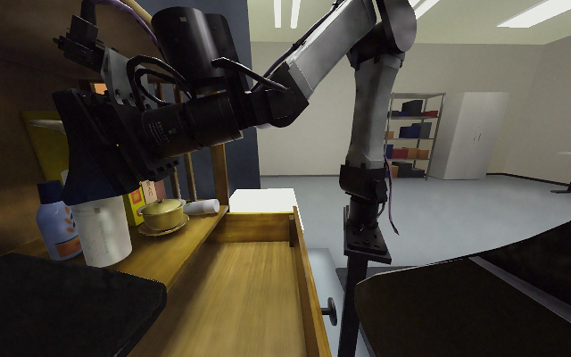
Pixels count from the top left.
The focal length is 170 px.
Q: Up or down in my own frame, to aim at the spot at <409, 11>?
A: up
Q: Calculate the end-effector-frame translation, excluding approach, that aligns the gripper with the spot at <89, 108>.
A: 16.8 centimeters left and 10.0 centimeters up
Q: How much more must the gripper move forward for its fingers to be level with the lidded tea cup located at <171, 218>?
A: 28.0 centimeters
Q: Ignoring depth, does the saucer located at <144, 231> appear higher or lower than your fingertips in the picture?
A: higher
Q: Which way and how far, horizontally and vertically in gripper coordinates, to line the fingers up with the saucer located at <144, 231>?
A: 29.1 centimeters left and 10.0 centimeters down
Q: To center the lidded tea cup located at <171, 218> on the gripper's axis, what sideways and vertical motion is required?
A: 23.3 centimeters left and 7.1 centimeters down
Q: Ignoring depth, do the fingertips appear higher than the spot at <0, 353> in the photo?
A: yes
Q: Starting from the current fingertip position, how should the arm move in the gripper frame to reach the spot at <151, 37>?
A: 15.9 centimeters left, 20.9 centimeters up and 16.1 centimeters forward
